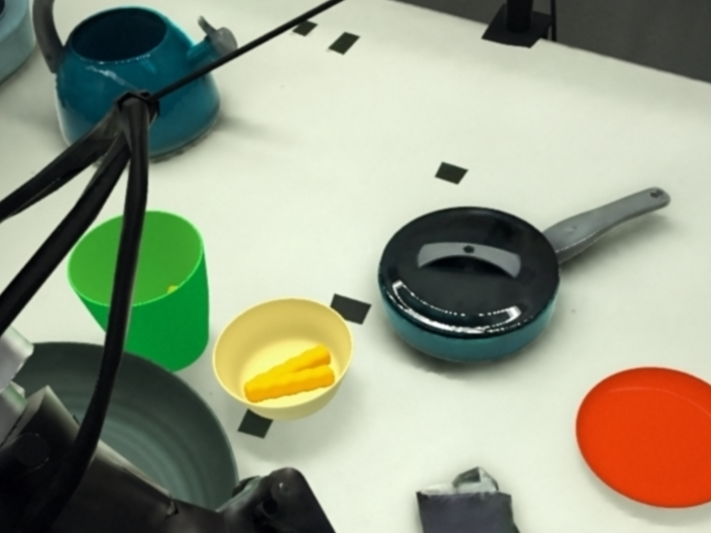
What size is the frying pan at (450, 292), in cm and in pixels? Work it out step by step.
Physical span ≈ 11.2 cm
Edge pixels: (379, 271), (559, 271)
Span in pixels = 559 − 379 = 180 px
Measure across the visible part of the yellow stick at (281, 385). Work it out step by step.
Physical span ≈ 5.3 cm
Edge pixels: (245, 393), (333, 374)
Span in pixels = √((333 − 245)² + (393 − 374)²) = 90 px
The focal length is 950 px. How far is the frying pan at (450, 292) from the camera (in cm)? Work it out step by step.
Distance from the camera = focal length × physical span ÷ span in pixels = 950 × 11.2 ÷ 180 = 59.1 cm
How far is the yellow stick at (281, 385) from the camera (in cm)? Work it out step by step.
Distance from the camera = focal length × physical span ÷ span in pixels = 950 × 5.3 ÷ 90 = 55.9 cm
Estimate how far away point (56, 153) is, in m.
0.73
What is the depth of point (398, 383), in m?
0.58
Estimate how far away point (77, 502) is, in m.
0.24
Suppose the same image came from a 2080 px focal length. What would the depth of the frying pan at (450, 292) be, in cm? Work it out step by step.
Distance from the camera = focal length × physical span ÷ span in pixels = 2080 × 11.2 ÷ 180 = 129.4 cm
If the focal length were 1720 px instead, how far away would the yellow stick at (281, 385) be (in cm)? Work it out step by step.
Distance from the camera = focal length × physical span ÷ span in pixels = 1720 × 5.3 ÷ 90 = 101.3 cm
